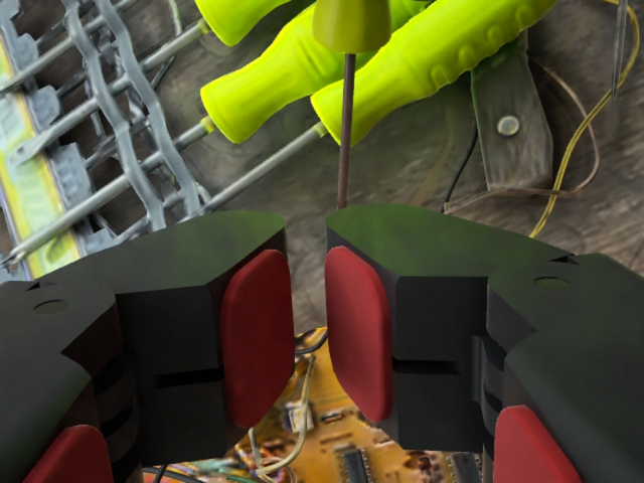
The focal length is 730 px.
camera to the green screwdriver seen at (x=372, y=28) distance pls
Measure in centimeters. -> 17.7
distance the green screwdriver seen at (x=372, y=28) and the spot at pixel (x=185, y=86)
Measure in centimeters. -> 14.3
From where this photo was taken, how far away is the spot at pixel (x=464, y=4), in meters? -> 0.227
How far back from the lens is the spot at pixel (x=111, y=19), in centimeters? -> 29.9
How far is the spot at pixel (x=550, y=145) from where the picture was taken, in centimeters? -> 23.9
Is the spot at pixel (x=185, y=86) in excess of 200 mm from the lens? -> Yes
